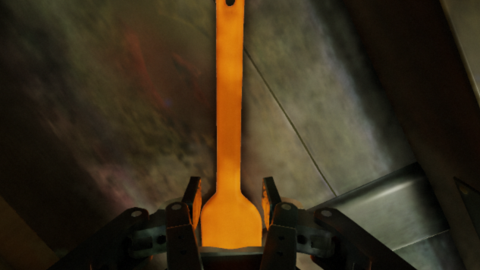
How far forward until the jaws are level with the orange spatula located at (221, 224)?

1.4 in

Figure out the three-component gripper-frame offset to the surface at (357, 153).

right by 4.1 in, up by 0.6 in, forward by 1.3 in

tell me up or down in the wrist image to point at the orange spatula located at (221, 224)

down

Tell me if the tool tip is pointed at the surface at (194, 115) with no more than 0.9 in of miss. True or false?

false

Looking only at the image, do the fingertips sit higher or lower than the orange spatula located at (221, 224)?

higher

